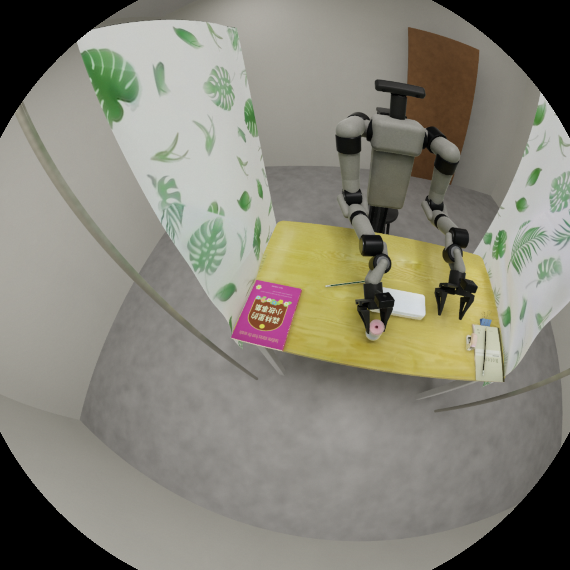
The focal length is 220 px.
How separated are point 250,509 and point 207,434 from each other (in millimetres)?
584

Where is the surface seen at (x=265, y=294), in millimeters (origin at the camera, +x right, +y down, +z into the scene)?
(-71, 33, 792)

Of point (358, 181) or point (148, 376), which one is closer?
point (358, 181)

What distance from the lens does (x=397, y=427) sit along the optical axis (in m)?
1.03

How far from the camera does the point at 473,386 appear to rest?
103.5 cm

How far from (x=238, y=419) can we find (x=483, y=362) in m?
1.33

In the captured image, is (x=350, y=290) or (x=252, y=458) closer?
(x=350, y=290)

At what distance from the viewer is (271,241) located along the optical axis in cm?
96.0

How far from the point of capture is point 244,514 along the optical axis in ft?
2.67

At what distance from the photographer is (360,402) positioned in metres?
1.17

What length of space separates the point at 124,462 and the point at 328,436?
154.5cm

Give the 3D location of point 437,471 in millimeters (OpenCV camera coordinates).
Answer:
(957, 1167, 787)

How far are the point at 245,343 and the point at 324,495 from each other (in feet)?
3.76

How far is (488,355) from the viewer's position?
52.9 centimetres

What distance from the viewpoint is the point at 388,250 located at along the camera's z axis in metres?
0.85

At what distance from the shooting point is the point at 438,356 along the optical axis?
1.915 ft

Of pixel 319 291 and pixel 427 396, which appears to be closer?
pixel 319 291
